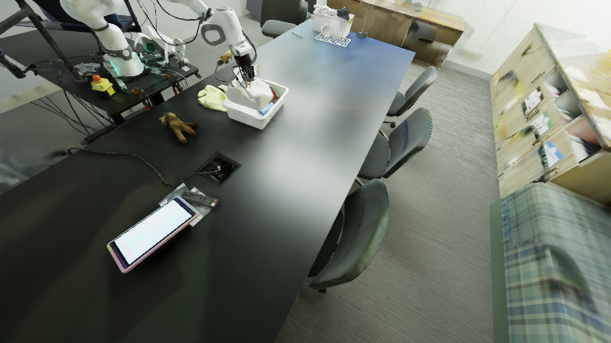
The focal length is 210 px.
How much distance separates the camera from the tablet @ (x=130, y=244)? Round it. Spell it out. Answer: Seventy-five centimetres.
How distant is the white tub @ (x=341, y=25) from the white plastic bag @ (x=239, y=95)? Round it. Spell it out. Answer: One hundred fifty-five centimetres.
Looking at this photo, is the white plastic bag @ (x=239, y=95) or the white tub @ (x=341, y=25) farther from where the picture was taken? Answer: The white tub.
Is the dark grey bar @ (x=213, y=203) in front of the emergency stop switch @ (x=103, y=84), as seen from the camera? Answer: Yes.
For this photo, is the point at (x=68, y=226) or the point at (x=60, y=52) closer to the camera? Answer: The point at (x=68, y=226).
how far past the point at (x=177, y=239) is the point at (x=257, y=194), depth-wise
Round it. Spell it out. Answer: Sixteen centimetres.
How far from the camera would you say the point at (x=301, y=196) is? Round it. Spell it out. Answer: One hundred one centimetres.
